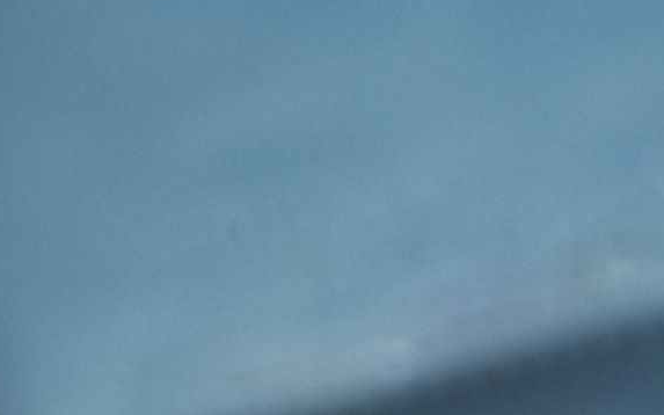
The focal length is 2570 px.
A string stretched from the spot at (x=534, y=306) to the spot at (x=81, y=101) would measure 0.7 m.
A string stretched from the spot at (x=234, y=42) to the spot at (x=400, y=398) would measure 0.7 m.
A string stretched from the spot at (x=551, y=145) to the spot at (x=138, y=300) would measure 0.6 m.
